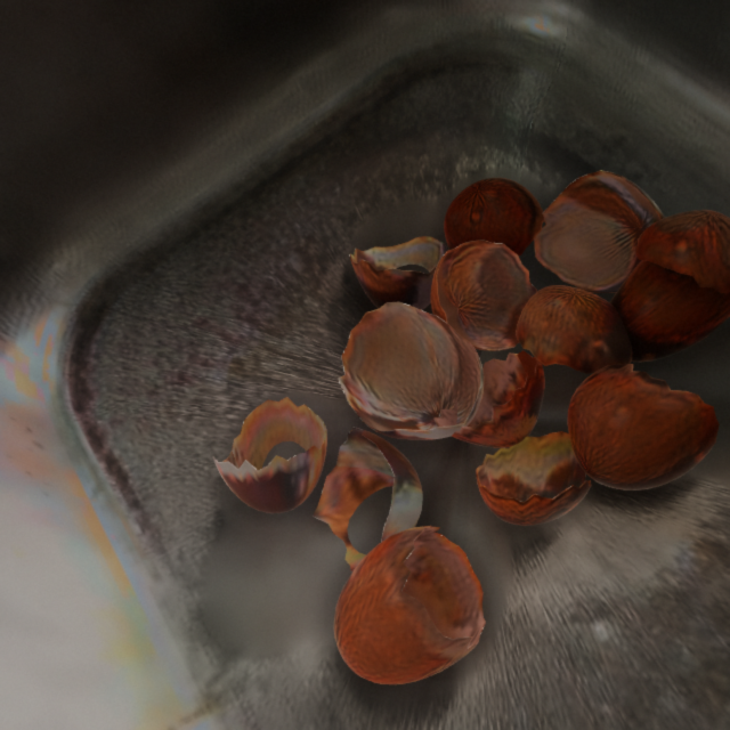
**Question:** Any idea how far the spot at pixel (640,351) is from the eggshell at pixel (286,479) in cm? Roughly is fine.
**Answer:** 13

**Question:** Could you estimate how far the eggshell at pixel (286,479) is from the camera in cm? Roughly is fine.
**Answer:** 26

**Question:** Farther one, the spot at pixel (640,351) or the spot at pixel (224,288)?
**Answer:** spot at pixel (224,288)

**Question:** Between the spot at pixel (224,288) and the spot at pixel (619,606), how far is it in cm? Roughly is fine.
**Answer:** 21

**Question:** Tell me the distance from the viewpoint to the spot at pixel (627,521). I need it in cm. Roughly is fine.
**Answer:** 25

